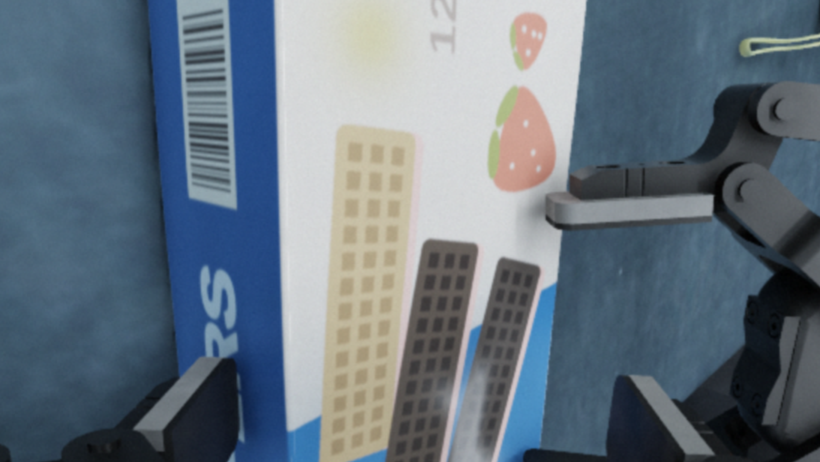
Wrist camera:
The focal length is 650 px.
Question: To grab the surface at (90, 161), do I steer left or right?
Answer: left

Question: Tell me the sideways distance I'd have to cover to line up with the surface at (597, 275). (Unit: centimetres)
Answer: right by 8.1

Question: Please say whether the surface at (718, 335) lies to the right of the robot's hand. Return a boolean.
Answer: true

